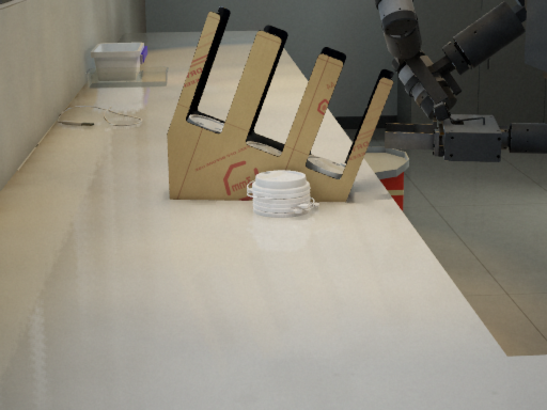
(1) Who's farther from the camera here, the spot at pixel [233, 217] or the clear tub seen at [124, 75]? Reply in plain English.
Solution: Between the spot at pixel [233, 217] and the clear tub seen at [124, 75], the object deeper in the scene is the clear tub seen at [124, 75].
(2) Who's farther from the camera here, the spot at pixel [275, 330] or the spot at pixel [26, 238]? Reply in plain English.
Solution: Between the spot at pixel [275, 330] and the spot at pixel [26, 238], the object deeper in the scene is the spot at pixel [26, 238].
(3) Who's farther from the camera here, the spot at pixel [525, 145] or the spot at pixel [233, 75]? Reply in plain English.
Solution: Between the spot at pixel [525, 145] and the spot at pixel [233, 75], the object deeper in the scene is the spot at pixel [233, 75].
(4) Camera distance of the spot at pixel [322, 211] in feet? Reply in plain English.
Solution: The distance between the lens and the spot at pixel [322, 211] is 5.4 feet.
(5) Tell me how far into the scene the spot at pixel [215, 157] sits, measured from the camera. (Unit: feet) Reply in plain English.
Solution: The spot at pixel [215, 157] has a depth from the camera of 5.6 feet.
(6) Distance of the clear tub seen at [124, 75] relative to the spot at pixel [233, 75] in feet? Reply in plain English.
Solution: Measured point to point, the spot at pixel [233, 75] and the clear tub seen at [124, 75] are 1.3 feet apart.
